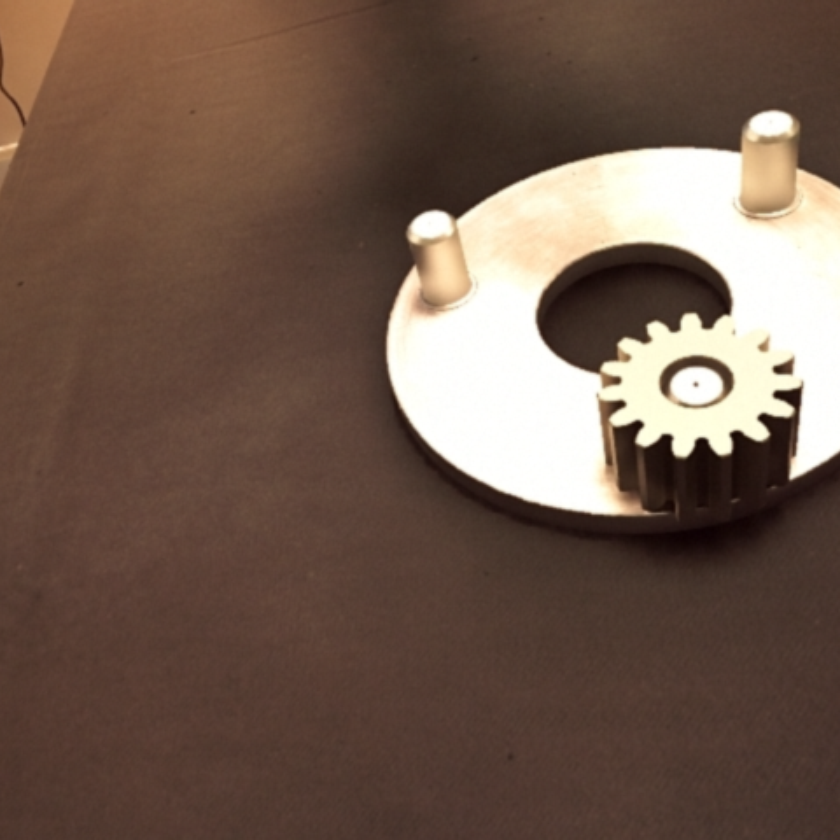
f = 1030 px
Looking at the image, does the gear seen at column 735, row 468 sit to the right of the end effector? True or false? Answer: True.
Looking at the image, does the spot at column 189, row 382 sit to the right of the end effector? True or false? Answer: False.
Looking at the image, does the spot at column 517, row 728 sit to the right of the end effector? True or false? Answer: True.
Would the hand remain short of the gear seen at column 735, row 468 following a 20cm forward move along its axis? True or false? Answer: False.
In the wrist camera, up or down from the end effector centerline, how far is the spot at column 373, row 770? Answer: Down: 9.7cm.
How deep is the spot at column 517, row 728 relative to the fingertips, in the gripper's pointing direction? Answer: 9.7cm.
Which vertical adjustment, up or down in the camera picture, aims the jaws straight at the spot at column 517, row 728? Answer: Down.
